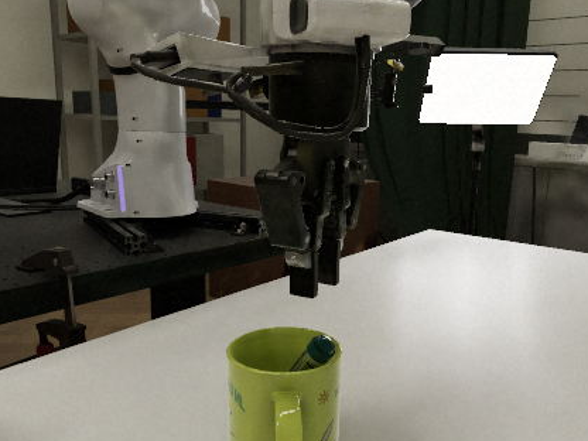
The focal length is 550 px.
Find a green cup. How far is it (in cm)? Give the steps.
Position in the image: (263, 395)
Edge pixels: (227, 412), (338, 412)
Size in the image = 338 - 227 = 111 px
Actual size ≈ 8.0 cm
Distance = focal length * actual size / size in the image = 550 * 8.0 / 111 = 39.6 cm
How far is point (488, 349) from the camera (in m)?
0.655
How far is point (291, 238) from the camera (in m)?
0.381
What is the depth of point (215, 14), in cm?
94.8
